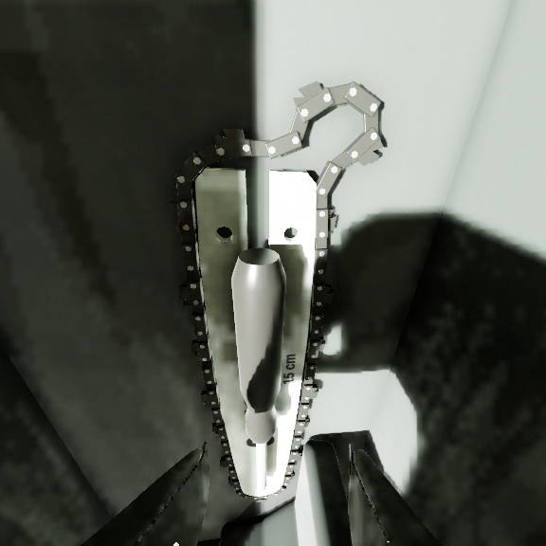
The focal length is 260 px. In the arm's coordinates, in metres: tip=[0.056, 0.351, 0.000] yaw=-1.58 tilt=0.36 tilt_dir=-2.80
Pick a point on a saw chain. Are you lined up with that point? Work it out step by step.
Saw chain: at (355, 152)
Spot straight below the gripper: (273, 398)
Gap right in the picture: about 0.026 m
Gap up in the picture: about 0.079 m
Picture right, in the arm's axes = (cos(yaw), sin(yaw)) = (cos(-1.58), sin(-1.58)) = (-0.009, -1.000)
Picture up, in the arm's axes = (-sin(yaw), cos(yaw)) = (1.000, -0.009)
Move = gap right * picture right + gap up * picture up = 0.026 * (-0.009, -1.000) + 0.079 * (1.000, -0.009) = (0.079, -0.027) m
Target = tip + move = (0.056, 0.351) + (0.079, -0.027) = (0.135, 0.324) m
Length of the move = sqrt(0.079^2 + (-0.027)^2) = 0.083 m
Lined up (within 0.02 m)? 0.083 >= 0.02, so no
